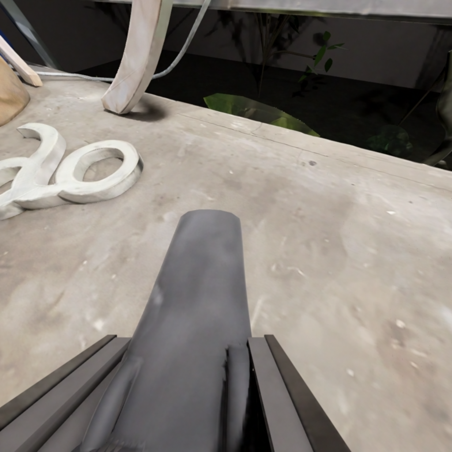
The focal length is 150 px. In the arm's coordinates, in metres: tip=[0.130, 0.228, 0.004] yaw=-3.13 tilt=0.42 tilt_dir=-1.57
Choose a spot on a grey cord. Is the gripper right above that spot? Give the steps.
Grey cord: at (203, 8)
Spot straight below the gripper: (201, 344)
Error right in the picture: about -0.014 m
Error up in the picture: about 0.359 m
Picture right, in the arm's axes = (cos(yaw), sin(yaw)) = (cos(-3.13), sin(-3.13)) = (-1.000, -0.012)
Picture up, in the arm's axes = (-sin(yaw), cos(yaw)) = (0.012, -1.000)
Move = error right * picture right + error up * picture up = -0.014 * (-1.000, -0.012) + 0.359 * (0.012, -1.000) = (0.018, -0.359) m
New position = tip + move = (0.130, 0.228) + (0.018, -0.359) = (0.148, -0.131) m
Length of the move = sqrt(0.018^2 + (-0.359)^2) = 0.359 m
Lined up (within 0.02 m)? 0.359 >= 0.02, so no
